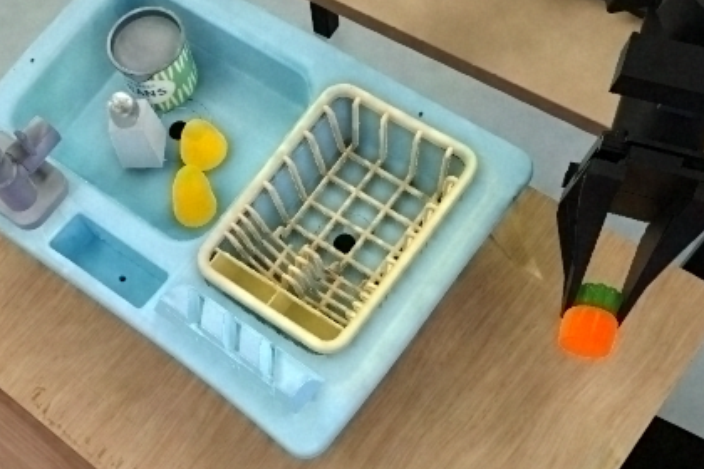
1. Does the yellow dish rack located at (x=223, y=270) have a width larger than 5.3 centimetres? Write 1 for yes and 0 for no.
1
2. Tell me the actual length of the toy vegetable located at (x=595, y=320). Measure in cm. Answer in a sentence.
It measures roughly 5.0 centimetres.
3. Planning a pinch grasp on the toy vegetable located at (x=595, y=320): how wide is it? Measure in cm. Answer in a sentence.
That'd be about 3.2 centimetres.
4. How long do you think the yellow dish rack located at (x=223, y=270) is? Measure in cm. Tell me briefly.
Roughly 18.5 centimetres at its longest.
